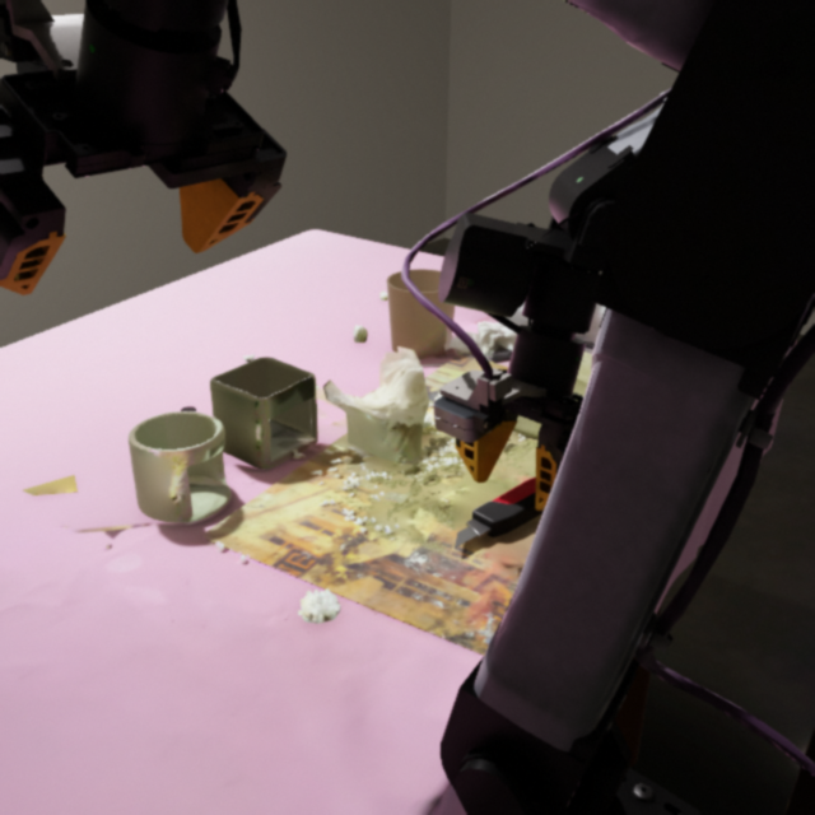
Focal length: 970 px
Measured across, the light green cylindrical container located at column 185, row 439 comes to 8 cm.
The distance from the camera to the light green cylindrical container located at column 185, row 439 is 87 cm.
